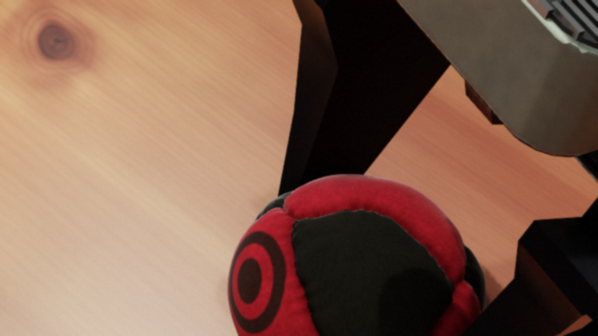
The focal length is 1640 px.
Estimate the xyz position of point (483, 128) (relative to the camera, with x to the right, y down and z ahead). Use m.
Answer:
(0.059, -0.013, 0.526)

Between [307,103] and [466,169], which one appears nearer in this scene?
[307,103]

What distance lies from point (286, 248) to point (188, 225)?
125 mm

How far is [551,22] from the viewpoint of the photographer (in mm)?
263

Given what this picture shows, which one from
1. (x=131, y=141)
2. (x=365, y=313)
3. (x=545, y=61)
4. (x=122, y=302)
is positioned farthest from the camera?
(x=131, y=141)

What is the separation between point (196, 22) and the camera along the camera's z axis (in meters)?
0.551

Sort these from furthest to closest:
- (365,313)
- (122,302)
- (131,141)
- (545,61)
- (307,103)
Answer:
(131,141), (122,302), (307,103), (365,313), (545,61)

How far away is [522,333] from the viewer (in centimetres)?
35.8

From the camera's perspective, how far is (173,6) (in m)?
0.556

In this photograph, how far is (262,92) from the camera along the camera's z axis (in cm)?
53.4

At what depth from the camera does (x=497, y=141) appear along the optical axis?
20.60 inches

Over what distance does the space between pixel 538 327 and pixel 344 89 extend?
0.080 metres

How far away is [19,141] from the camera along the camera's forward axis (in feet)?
1.711

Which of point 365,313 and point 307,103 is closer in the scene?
point 365,313

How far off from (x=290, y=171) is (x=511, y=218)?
11.6 centimetres

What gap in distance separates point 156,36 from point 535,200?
0.138 meters

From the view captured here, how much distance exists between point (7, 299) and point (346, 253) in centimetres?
15.0

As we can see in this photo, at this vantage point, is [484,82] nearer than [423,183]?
Yes

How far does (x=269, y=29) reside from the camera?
0.550 meters

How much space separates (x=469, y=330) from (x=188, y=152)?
0.562 ft

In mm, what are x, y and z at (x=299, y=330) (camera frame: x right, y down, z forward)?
(0, 37, 376)

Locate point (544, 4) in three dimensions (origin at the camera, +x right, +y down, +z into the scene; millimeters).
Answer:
(40, -26, 263)

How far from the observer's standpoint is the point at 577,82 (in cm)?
26.5
